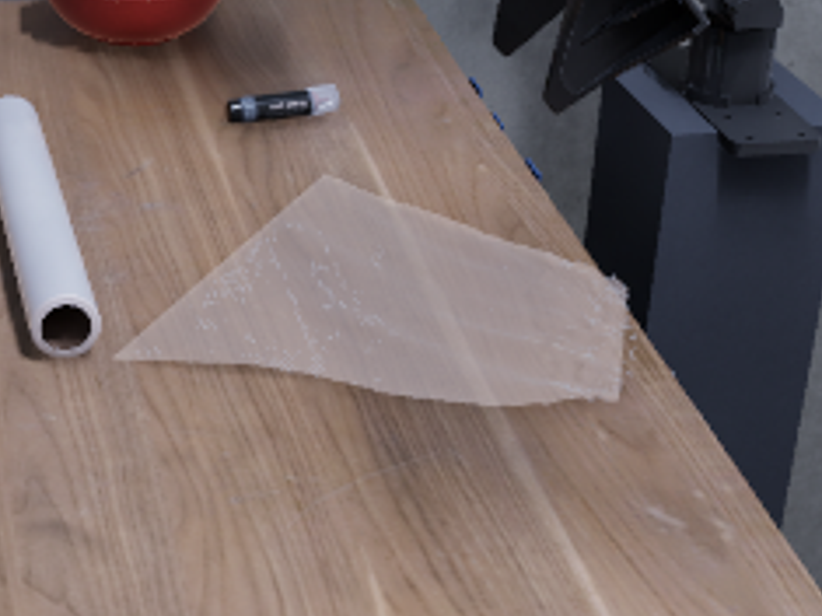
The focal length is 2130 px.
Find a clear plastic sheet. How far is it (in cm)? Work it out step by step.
Pixel: (470, 327)
Endpoints: (217, 266), (625, 319)
Apparent size = √((625 − 217)² + (319 − 266)²) = 411 px
Real size ≈ 25.4 cm
Distance from the camera = focal length × real size / apparent size = 2130 × 25.4 / 411 = 131.6 cm
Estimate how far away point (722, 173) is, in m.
1.569
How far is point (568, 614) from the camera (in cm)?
102.2
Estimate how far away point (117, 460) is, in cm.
114.6
